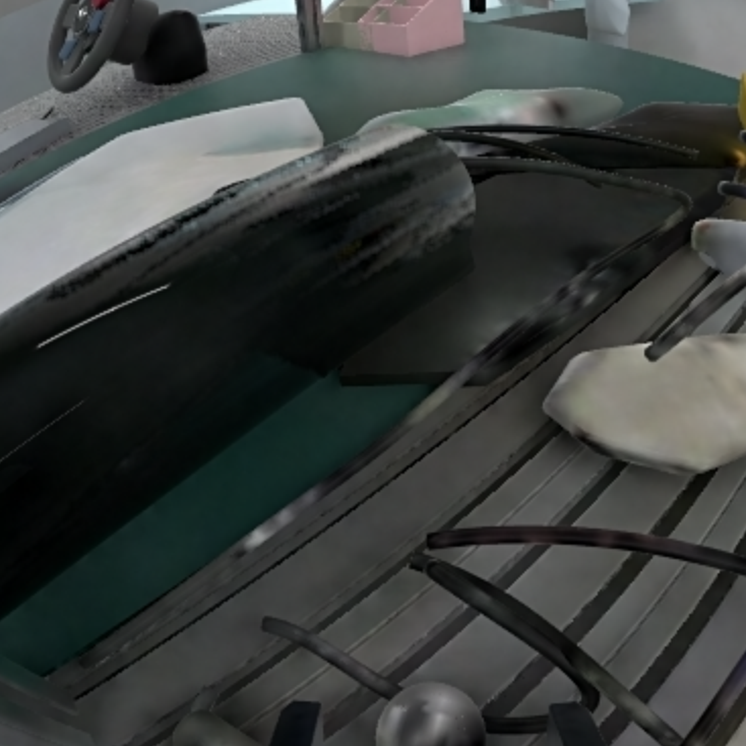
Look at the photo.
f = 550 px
For alignment with the off-white angular block located at (677, 395), what lateral step should the arm take, in meters? Just the number. Use signs: + is right.
0.093
wrist view, how much up or down to line the jaws with the off-white angular block located at (677, 395), in meters? Just the number. Use signs: + is up.
0.082
For alignment with the surface at (287, 269), how should the TCP move sideways and vertically in the tool frame, in meters? Just the number. Use signs: + is right and up.
[-0.043, 0.121]
Looking at the wrist feed, should the fingers be moved up or down to point at the surface at (208, 222)?
up
How far must you still advance to be level with the off-white angular block located at (677, 395), in meters? Just the number.
0.074
how far do I still have to push forward to be even with the surface at (287, 269)
Report lengths in meters. Just the number.
0.041
Sideways adjustment for the surface at (208, 222), in meters? Just the number. Count right as positive.
-0.072
